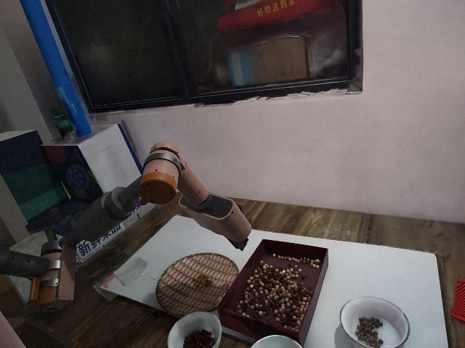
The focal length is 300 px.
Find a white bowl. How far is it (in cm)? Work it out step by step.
Position in the image: (192, 321)
Edge pixels: (170, 329), (221, 329)
Apparent size = 221 - 170 = 51 px
Physical size ~ 10.8 cm
Depth = focal length * physical size / apparent size = 300 * 10.8 / 51 = 63.5 cm
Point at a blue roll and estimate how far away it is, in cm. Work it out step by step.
Position in the image: (54, 61)
Edge pixels: (47, 70), (63, 63)
Apparent size = sqrt((63 - 47)**2 + (70 - 63)**2) = 17 px
Physical size ~ 6.0 cm
Depth = focal length * physical size / apparent size = 300 * 6.0 / 17 = 105.9 cm
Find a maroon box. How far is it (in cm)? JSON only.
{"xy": [252, 328], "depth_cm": 59.7}
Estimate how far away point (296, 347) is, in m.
0.544
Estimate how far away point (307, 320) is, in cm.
58.7
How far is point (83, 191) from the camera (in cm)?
123.2
